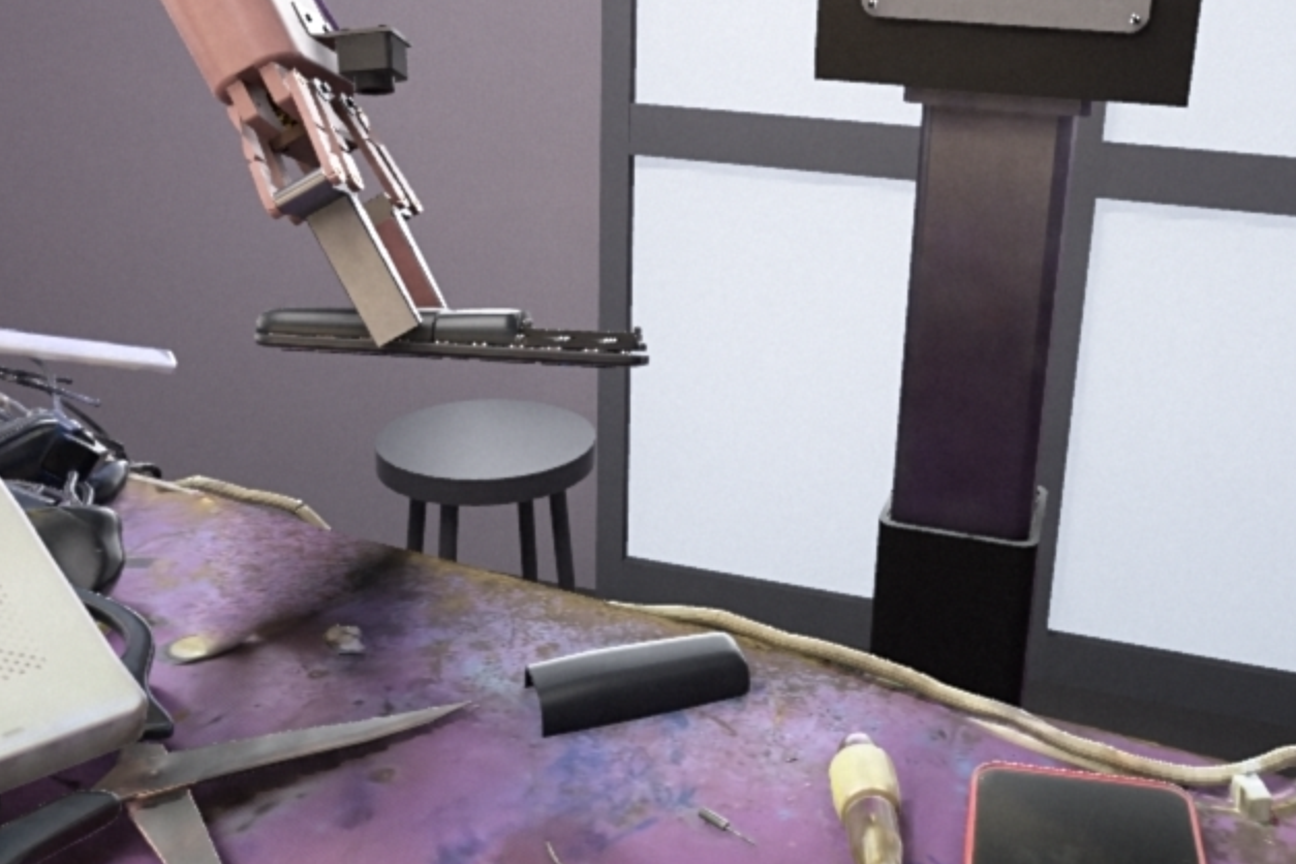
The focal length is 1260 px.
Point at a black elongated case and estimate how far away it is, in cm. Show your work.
Position in the image: (592, 681)
Edges: (539, 700), (745, 659)
Apparent span = √((745 - 539)² + (700 - 659)²) = 210 px
Physical span ≈ 8.4 cm
Distance = focal length · physical span / apparent span = 1260 · 8.4 / 210 = 50.4 cm
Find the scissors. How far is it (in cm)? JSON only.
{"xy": [172, 807], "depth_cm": 42.0}
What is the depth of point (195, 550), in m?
0.611
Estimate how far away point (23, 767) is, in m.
0.398
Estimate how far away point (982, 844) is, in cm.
42.1
